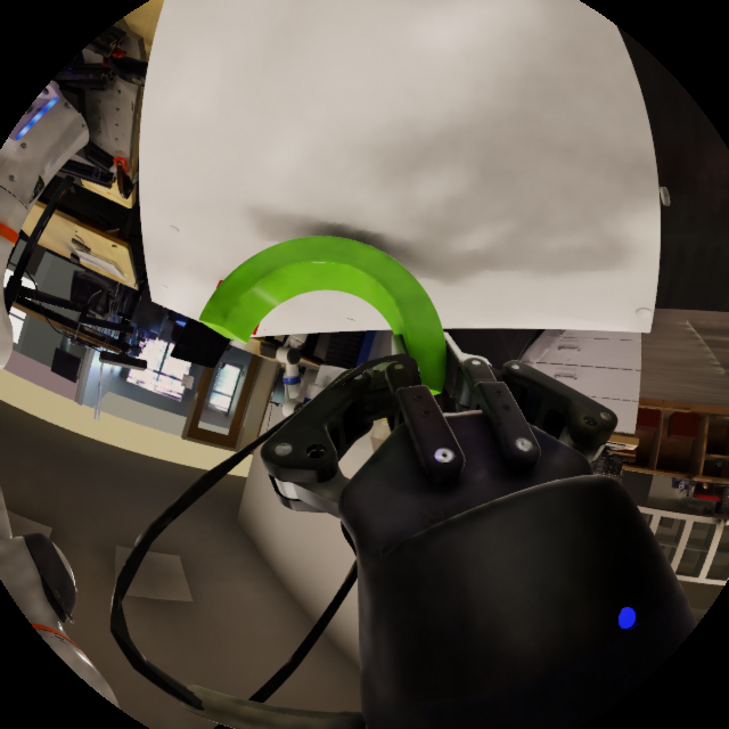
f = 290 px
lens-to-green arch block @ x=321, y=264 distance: 6.3 inches
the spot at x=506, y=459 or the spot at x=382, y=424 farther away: the spot at x=382, y=424
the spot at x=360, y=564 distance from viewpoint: 2.2 inches
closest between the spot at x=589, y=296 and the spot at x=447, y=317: the spot at x=589, y=296
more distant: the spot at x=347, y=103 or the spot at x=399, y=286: the spot at x=399, y=286
